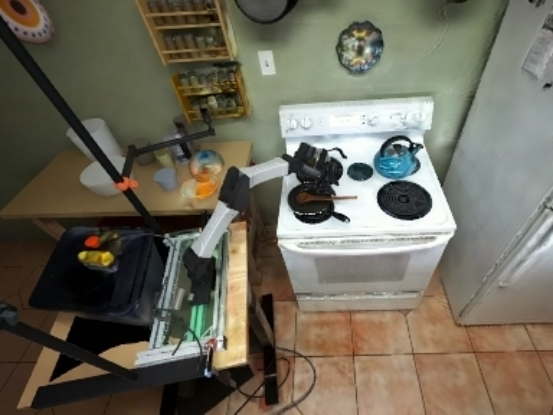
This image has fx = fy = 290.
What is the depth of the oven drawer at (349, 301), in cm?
177.3
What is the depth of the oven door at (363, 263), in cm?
142.5
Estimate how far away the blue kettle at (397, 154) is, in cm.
131.1
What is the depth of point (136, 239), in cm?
102.5
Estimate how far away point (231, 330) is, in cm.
99.9
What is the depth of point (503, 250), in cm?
123.6
